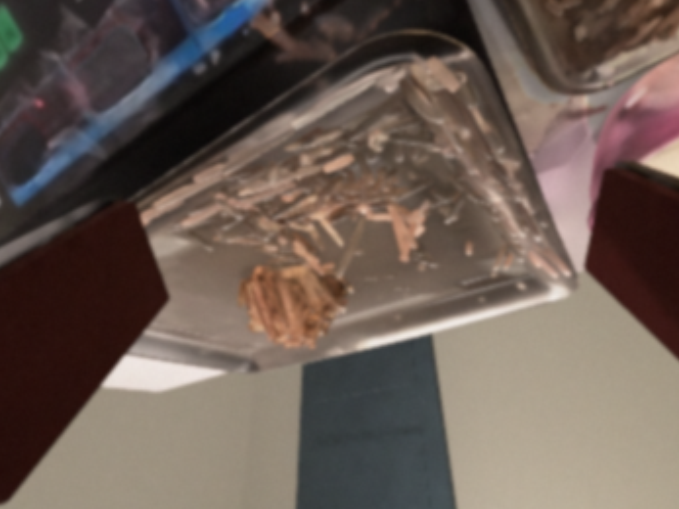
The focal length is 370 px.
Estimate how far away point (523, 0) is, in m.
0.192
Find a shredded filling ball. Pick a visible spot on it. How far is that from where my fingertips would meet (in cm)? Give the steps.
Where the fingertips would meet: pixel (375, 236), depth ≈ 7.6 cm
Shredded filling ball: pixel (300, 308), depth ≈ 21.3 cm
Ahead = object depth - fingertip depth = 21.3 - 7.6 = 13.7 cm
Right of the fingertips ≈ -4.6 cm
Down from the fingertips ≈ 4.4 cm
Total distance = sqrt(ahead^2 + right^2 + down^2) = sqrt(13.7^2 + (-4.6)^2 + 4.4^2) = 15.1 cm
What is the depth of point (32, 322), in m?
0.048
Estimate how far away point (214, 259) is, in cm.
20.8
